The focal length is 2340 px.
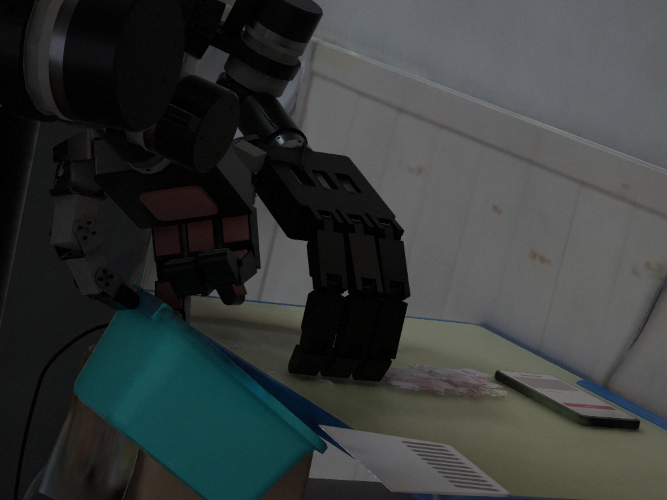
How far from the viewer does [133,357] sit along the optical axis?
2037 millimetres

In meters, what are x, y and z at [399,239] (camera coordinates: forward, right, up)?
(2.261, 0.064, 0.010)

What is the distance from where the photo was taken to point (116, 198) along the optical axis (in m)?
2.039

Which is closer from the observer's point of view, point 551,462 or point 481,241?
point 551,462

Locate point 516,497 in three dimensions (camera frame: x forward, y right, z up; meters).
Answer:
(1.953, 0.153, -0.206)

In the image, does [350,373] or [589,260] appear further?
[589,260]

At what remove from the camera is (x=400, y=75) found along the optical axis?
2893 mm

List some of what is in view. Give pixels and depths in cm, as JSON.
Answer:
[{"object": "pile overlapping scraps", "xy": [438, 390], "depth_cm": 228.1}, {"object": "teal plastic bin", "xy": [204, 439], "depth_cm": 205.3}, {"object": "white slotted panel", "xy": [444, 469], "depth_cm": 199.0}, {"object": "black cable", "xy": [36, 392], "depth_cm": 243.9}, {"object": "smartphone", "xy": [562, 392], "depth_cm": 236.9}]

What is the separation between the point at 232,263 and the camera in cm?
203.0

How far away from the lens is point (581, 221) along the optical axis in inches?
100.29

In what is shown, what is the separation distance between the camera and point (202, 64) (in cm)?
334.7

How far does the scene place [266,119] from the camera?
240.4cm

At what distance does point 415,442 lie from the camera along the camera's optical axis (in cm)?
205.7

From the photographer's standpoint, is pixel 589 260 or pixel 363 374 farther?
pixel 589 260

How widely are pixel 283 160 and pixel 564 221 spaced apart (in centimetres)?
40.6

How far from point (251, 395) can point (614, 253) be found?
1.925 ft

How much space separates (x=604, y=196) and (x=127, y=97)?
43.92 inches

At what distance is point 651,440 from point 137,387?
1.817 ft
